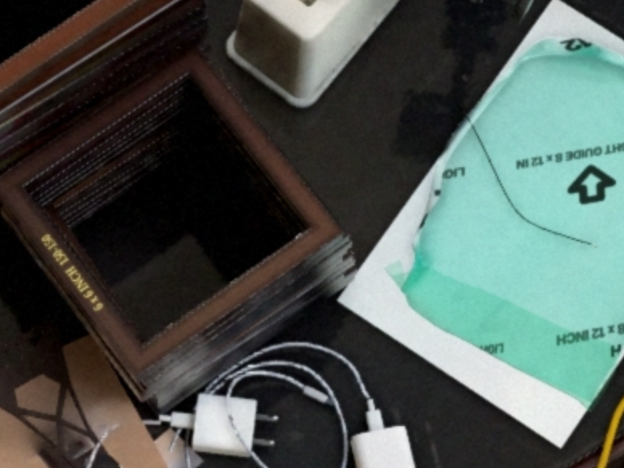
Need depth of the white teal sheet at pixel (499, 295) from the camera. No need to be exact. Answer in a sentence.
In this image, the depth of the white teal sheet at pixel (499, 295) is roughly 7 feet.
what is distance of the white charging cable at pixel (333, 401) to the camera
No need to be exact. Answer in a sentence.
The distance from the camera to the white charging cable at pixel (333, 401) comes out to 7 feet.
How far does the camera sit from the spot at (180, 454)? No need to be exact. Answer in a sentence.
The spot at (180, 454) has a depth from the camera of 7 feet.
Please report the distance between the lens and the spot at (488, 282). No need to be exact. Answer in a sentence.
The spot at (488, 282) lies at roughly 7 feet from the camera.
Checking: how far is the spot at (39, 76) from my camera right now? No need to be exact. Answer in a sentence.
The camera is separated from the spot at (39, 76) by 6 feet.
